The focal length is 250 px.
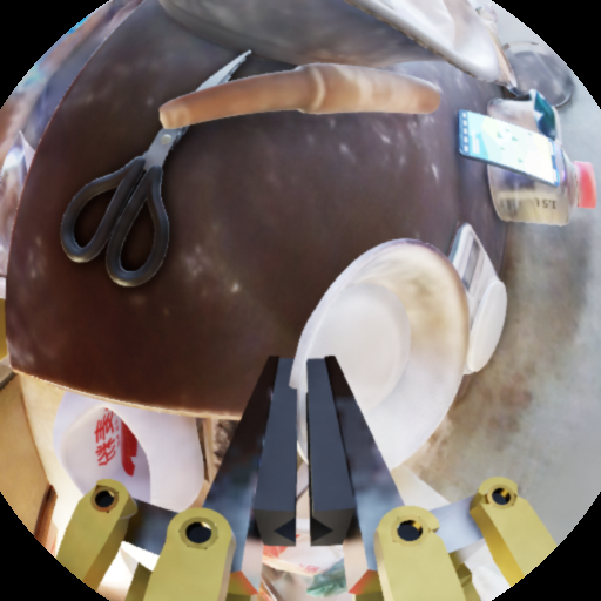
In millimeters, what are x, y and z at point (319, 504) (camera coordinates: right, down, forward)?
(4, 37, 34)

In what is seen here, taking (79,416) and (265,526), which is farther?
(79,416)

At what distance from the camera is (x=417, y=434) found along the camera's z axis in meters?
0.122

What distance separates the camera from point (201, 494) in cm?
41.9

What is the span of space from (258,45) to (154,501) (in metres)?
0.540

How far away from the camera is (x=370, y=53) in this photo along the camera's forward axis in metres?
0.102

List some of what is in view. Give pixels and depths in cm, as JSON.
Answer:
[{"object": "scissors", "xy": [150, 267], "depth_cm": 12.0}, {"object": "clear bottle", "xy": [520, 207], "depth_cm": 24.1}, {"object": "wooden rolling pin", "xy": [387, 96], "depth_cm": 13.2}, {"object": "mobile phone", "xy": [484, 130], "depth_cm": 19.9}]

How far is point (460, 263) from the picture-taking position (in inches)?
9.23

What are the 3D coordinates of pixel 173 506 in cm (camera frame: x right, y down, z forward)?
(-20.4, 32.9, 25.6)

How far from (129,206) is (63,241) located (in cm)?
4.7

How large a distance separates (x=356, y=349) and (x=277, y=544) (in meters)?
0.104

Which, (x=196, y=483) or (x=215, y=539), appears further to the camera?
(x=196, y=483)

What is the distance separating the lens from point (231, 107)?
103 mm

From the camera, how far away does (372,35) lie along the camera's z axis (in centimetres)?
7.4

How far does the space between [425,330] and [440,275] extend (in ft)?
0.139

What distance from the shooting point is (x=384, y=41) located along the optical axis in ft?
0.258

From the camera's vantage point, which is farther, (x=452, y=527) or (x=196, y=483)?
(x=196, y=483)

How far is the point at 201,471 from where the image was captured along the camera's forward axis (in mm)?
299
